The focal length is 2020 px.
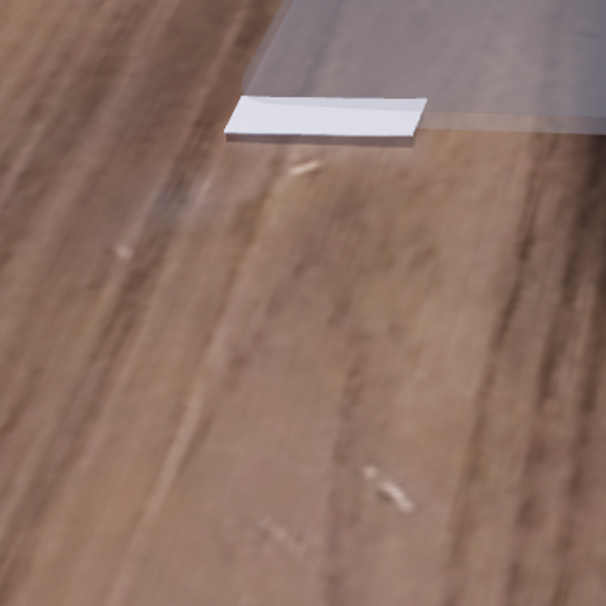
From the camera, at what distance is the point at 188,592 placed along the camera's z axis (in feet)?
0.743

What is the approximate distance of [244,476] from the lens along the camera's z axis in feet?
0.785

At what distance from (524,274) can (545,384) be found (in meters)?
0.022

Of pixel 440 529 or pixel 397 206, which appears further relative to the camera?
pixel 397 206

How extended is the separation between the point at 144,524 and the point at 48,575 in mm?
12

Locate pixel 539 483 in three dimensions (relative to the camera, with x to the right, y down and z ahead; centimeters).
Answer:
(2.7, 2.1, 23.1)

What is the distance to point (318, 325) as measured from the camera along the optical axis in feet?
0.849

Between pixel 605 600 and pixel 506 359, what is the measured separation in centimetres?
4.1

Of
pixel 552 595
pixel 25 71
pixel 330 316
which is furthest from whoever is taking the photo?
pixel 25 71

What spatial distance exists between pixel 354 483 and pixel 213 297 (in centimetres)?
4.2

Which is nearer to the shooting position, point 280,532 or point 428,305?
point 280,532

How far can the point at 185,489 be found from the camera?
239mm

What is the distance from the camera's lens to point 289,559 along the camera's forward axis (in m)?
0.228

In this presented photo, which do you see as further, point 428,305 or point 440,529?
point 428,305

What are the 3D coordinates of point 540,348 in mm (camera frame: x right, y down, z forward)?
(29, 6, 248)

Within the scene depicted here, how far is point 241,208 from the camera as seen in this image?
0.281 m

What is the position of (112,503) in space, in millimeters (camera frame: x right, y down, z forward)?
(-22, 24, 239)

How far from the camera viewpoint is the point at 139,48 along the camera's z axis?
0.319m

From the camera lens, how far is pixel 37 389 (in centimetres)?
25.8

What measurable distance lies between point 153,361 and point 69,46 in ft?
0.270

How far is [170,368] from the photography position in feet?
0.843

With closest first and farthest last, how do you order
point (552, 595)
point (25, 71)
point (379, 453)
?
point (552, 595) → point (379, 453) → point (25, 71)

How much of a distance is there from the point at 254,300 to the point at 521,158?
0.044 meters
